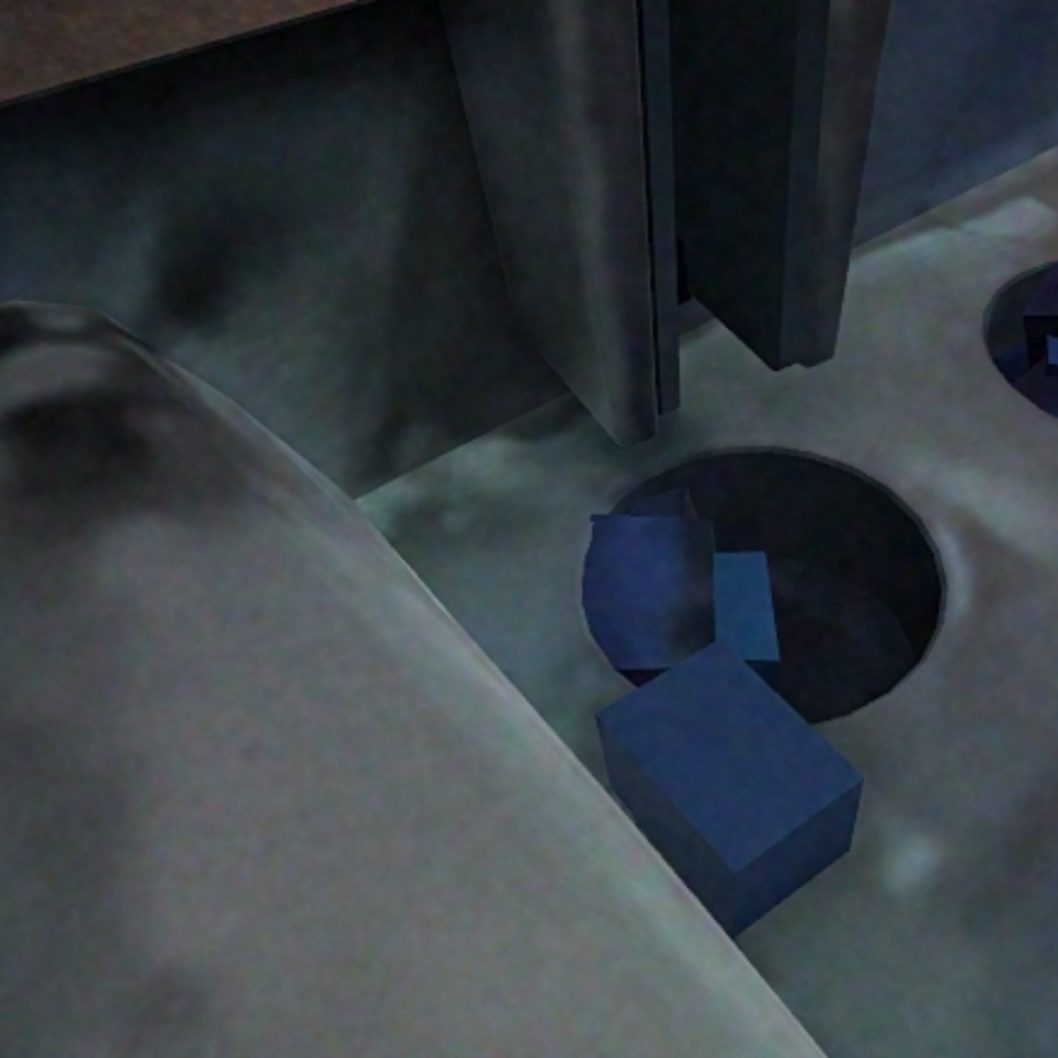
distance from camera to the small blue block seen at x=780, y=782: 3 in
